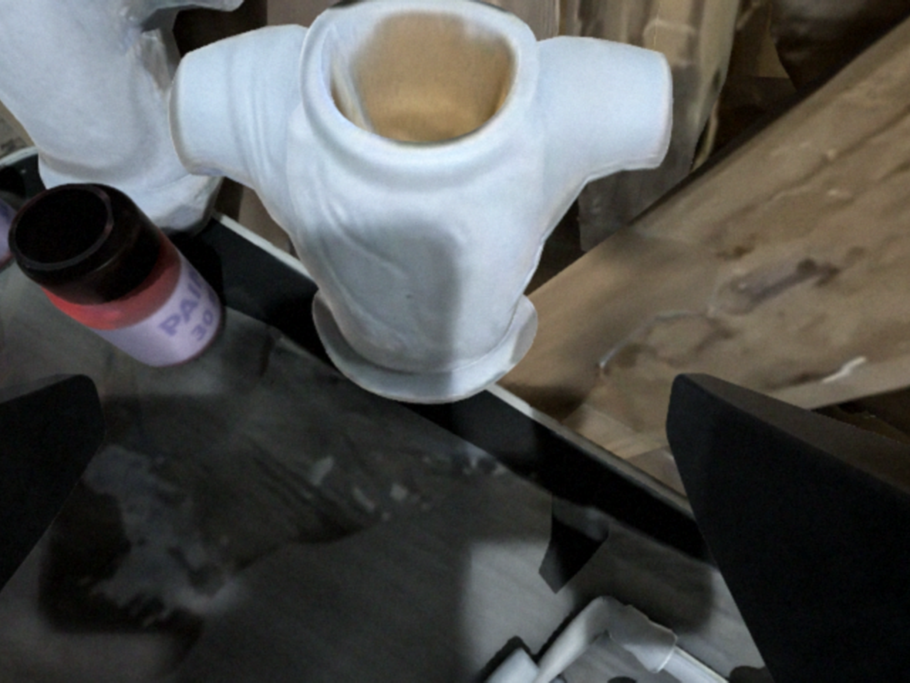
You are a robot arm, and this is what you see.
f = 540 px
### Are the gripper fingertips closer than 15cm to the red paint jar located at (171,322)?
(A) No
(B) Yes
(B)

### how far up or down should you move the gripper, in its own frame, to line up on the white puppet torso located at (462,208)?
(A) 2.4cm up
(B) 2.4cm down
(A)

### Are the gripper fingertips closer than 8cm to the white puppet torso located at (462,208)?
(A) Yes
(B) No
(A)

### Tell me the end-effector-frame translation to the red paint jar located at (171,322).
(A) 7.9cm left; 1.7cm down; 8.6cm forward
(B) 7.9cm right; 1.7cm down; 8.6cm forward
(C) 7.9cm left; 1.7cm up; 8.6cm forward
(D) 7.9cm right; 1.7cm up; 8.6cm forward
(A)

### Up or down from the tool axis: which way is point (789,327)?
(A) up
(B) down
(B)

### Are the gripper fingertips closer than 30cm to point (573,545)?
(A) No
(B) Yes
(B)

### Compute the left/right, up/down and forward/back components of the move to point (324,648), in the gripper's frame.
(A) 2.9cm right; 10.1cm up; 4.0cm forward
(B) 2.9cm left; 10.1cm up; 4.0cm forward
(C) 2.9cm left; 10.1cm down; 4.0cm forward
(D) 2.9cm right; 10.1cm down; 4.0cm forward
(C)

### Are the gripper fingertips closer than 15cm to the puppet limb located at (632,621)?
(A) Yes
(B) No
(A)

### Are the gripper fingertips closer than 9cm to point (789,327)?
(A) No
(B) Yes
(A)

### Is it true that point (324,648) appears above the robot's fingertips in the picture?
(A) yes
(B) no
(B)

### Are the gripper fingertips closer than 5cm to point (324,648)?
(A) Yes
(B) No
(B)

